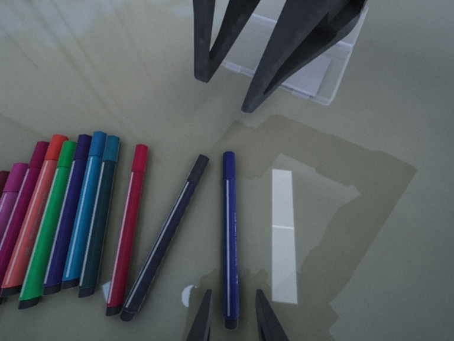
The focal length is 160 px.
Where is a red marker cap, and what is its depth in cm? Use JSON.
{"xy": [140, 167], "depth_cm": 14.0}
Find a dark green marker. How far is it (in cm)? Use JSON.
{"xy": [93, 270], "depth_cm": 11.3}
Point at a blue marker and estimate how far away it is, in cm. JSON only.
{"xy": [228, 314], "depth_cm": 10.3}
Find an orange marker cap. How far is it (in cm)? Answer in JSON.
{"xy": [57, 143], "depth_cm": 14.7}
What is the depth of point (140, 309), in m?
0.112
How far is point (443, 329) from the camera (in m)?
0.109
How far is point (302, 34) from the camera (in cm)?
6.8
